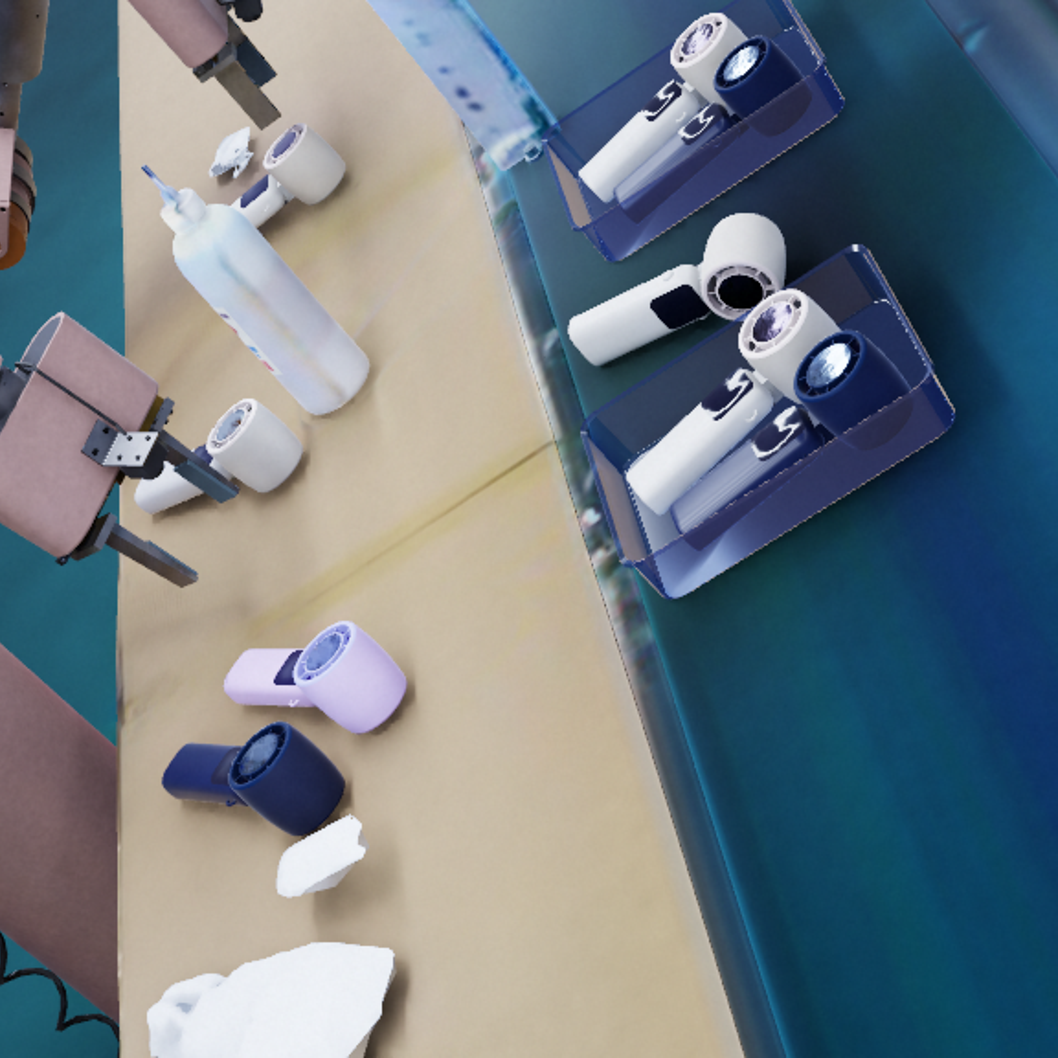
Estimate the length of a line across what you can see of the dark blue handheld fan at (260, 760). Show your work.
Physical size ≈ 5.5 cm
Edges: (246, 806), (272, 723)
Size in the image = √((272 - 246)² + (806 - 723)²) = 87 px
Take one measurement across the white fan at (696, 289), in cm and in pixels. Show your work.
Physical size ≈ 16.5 cm
Edges: (589, 360), (782, 234)
Size in the image = √((782 - 589)² + (360 - 234)²) = 230 px
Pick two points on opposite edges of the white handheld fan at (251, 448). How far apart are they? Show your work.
Physical size ≈ 7.3 cm
Edges: (218, 420), (286, 479)
Size in the image = √((286 - 218)² + (479 - 420)²) = 90 px
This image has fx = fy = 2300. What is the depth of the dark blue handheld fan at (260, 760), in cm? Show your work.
Depth = focal length · physical size / size in the image = 2300 · 5.5 / 87 = 145.4 cm
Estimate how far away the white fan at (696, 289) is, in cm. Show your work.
Depth = focal length · physical size / size in the image = 2300 · 16.5 / 230 = 165.0 cm
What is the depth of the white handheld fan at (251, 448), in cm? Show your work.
Depth = focal length · physical size / size in the image = 2300 · 7.3 / 90 = 186.6 cm
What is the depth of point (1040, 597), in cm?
122.4
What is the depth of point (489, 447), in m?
1.63
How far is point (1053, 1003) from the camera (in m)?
1.05
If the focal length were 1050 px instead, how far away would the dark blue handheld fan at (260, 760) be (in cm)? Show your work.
Depth = focal length · physical size / size in the image = 1050 · 5.5 / 87 = 66.4 cm
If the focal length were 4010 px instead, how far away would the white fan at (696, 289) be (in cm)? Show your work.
Depth = focal length · physical size / size in the image = 4010 · 16.5 / 230 = 287.7 cm
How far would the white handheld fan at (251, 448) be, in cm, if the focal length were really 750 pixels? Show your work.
Depth = focal length · physical size / size in the image = 750 · 7.3 / 90 = 60.8 cm
